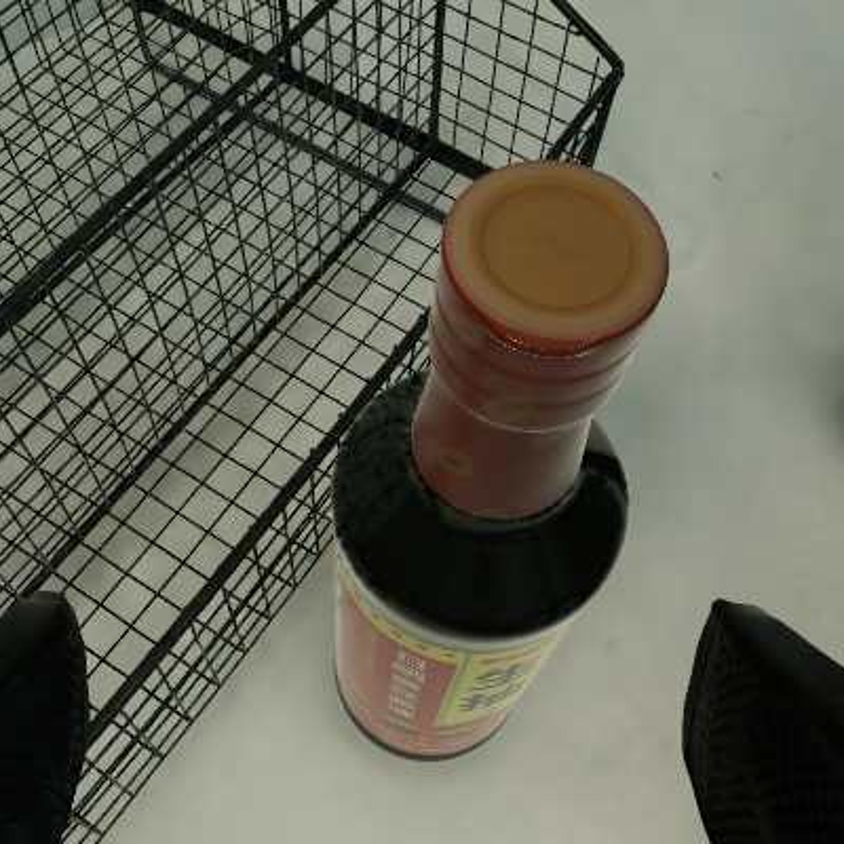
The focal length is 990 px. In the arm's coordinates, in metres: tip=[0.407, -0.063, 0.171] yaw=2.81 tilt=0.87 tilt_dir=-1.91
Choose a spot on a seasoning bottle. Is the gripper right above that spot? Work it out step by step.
Seasoning bottle: pixel (471, 570)
Spot straight below the gripper: (358, 841)
Gap right in the image ≈ 0.017 m
Gap up in the image ≈ 0.032 m
Image right, in the arm's axes = (cos(yaw), sin(yaw)) = (cos(2.81), sin(2.81)) = (-0.946, 0.326)
Image up, in the arm's axes = (-sin(yaw), cos(yaw)) = (-0.326, -0.946)
Move = gap right × image right + gap up × image up = 0.017 × (-0.946, 0.326) + 0.032 × (-0.326, -0.946) = (-0.027, -0.025) m
Target = tip + move = (0.407, -0.063) + (-0.027, -0.025) = (0.380, -0.088) m
Length of the move = √((-0.027)² + (-0.025)²) = 0.037 m
Lined up (within 0.02 m)? 0.037 ≥ 0.02, so no
